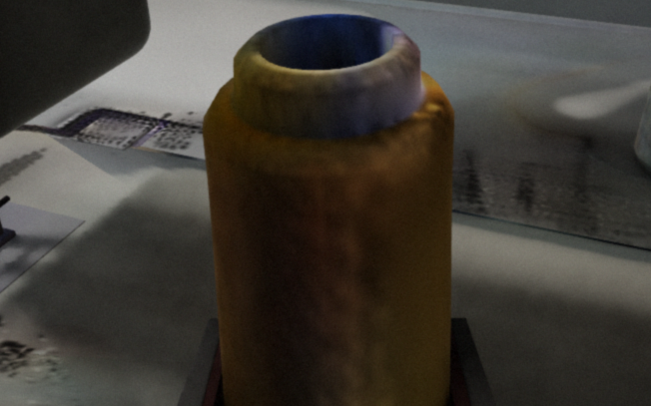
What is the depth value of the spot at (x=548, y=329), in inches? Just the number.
9.2
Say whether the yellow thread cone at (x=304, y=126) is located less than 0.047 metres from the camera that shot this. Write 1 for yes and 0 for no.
0
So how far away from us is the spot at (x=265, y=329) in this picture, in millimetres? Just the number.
122
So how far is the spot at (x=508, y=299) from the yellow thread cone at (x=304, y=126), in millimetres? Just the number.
159
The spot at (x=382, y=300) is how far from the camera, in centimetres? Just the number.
11.8
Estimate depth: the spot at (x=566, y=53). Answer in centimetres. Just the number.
41.9
